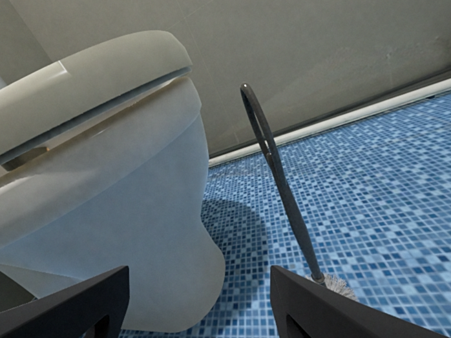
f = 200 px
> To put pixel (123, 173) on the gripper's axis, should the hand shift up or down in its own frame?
up
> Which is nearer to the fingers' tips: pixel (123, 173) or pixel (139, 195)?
pixel (123, 173)
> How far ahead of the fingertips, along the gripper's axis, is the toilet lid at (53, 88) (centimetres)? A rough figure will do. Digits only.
7
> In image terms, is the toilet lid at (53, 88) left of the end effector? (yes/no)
yes
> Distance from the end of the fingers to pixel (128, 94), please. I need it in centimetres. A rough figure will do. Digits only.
15
